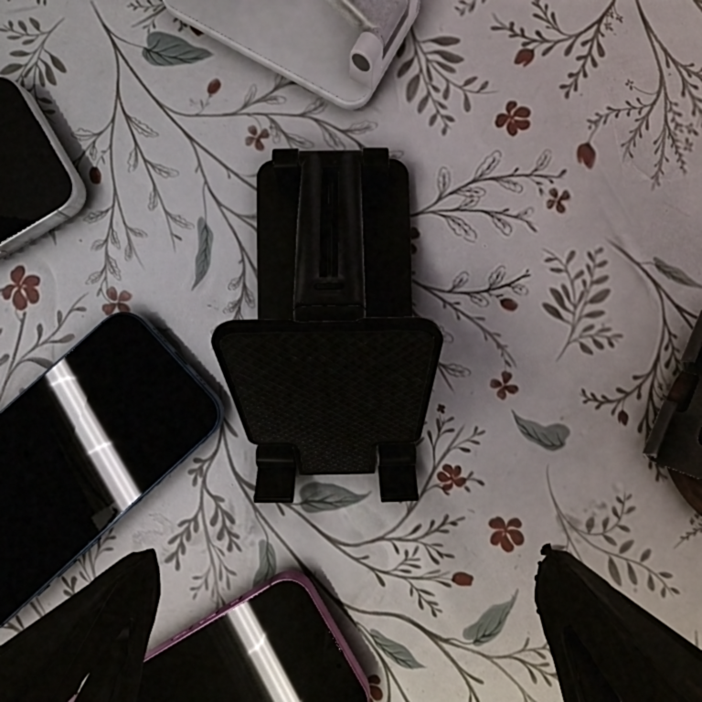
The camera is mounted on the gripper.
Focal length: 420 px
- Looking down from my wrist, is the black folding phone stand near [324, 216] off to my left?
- yes
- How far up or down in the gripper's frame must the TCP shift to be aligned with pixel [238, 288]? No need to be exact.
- up: 4 cm
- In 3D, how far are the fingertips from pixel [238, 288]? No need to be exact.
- 14 cm
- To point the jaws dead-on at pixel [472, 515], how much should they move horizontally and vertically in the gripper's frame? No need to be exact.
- right: 6 cm / down: 6 cm
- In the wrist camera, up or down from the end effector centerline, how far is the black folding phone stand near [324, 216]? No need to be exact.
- up: 7 cm
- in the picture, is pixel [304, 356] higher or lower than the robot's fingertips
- higher
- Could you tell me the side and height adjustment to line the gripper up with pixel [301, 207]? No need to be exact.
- left: 2 cm / up: 7 cm
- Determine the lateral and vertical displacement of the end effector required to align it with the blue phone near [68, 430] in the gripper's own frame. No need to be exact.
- left: 13 cm / down: 2 cm
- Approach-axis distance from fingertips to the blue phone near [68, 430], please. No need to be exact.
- 9 cm
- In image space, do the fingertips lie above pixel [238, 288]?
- no
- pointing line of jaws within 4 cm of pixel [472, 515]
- no
